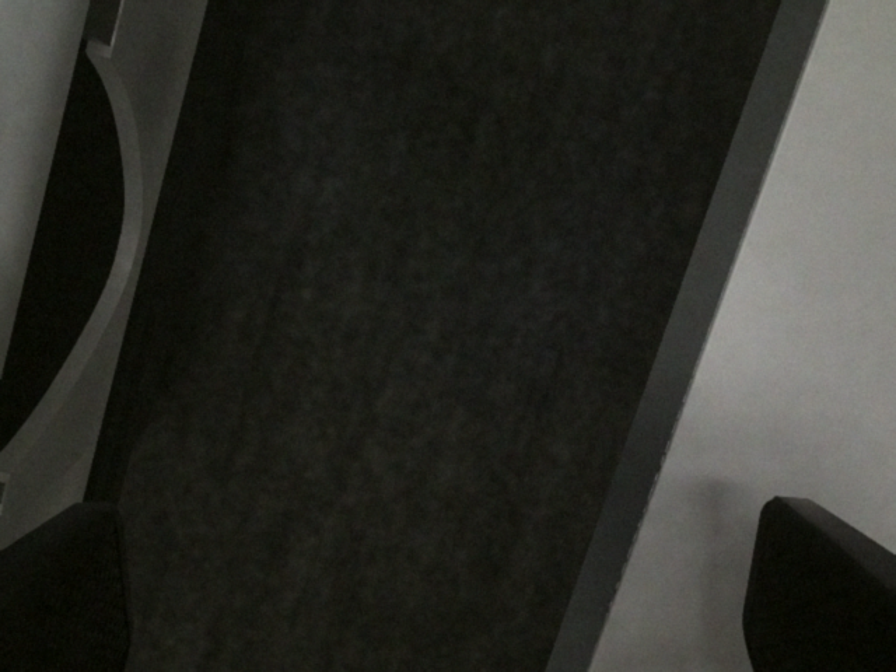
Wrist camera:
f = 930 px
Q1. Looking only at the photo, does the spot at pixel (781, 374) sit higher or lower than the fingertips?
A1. higher

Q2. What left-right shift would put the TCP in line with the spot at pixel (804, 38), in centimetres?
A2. right by 5.4 centimetres

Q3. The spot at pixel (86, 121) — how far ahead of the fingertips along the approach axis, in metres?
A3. 0.269 metres

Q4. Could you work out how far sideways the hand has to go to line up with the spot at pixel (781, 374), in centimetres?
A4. right by 5.3 centimetres

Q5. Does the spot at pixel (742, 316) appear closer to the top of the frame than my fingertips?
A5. yes

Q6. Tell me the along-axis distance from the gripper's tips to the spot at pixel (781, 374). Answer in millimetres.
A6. 26 millimetres

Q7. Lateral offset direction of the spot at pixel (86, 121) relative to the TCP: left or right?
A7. left

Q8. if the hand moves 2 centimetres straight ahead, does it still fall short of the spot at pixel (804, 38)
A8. yes

